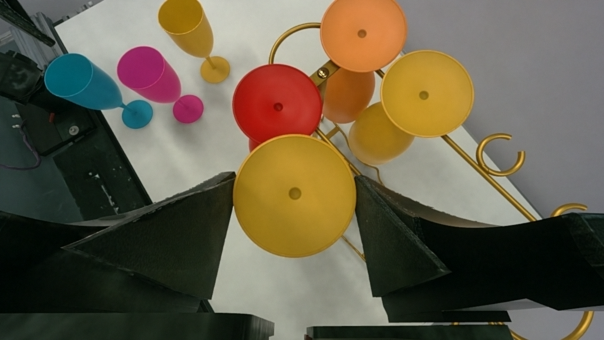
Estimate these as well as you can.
**Question:** Compare the pink wine glass at <156, 85> and the gold wine glass rack at <485, 170>: which is nearer the fingertips?
**Answer:** gold wine glass rack

